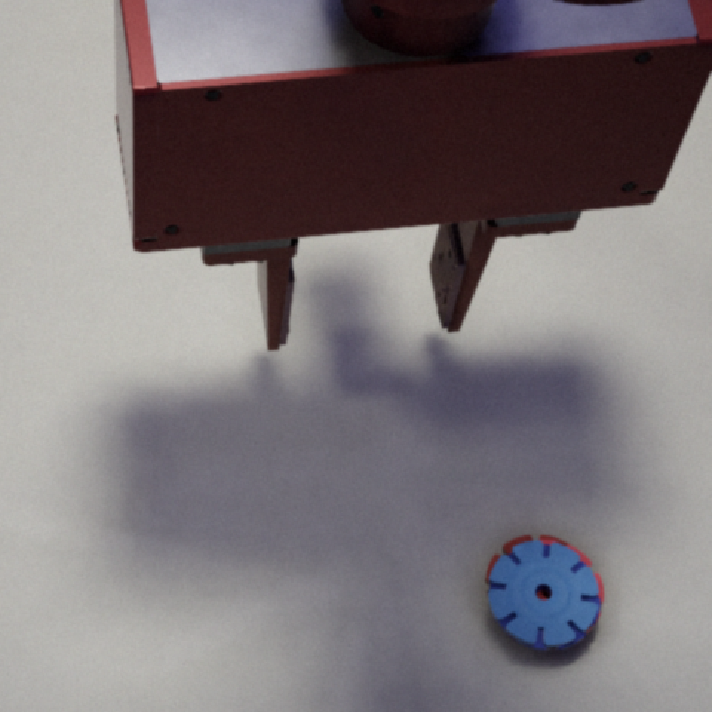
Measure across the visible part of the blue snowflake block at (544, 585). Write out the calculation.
Physical size ≈ 3.0 cm
Edge pixels: (536, 640), (551, 544)
Apparent size = √((551 − 536)² + (640 − 544)²) = 97 px
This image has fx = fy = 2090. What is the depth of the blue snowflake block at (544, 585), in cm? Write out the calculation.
Distance from the camera = focal length × physical size / apparent size = 2090 × 3.0 / 97 = 64.6 cm
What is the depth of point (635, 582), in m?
0.633
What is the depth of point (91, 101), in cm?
70.4
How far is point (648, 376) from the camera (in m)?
0.664
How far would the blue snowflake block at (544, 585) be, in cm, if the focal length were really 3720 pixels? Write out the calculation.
Distance from the camera = focal length × physical size / apparent size = 3720 × 3.0 / 97 = 115.1 cm
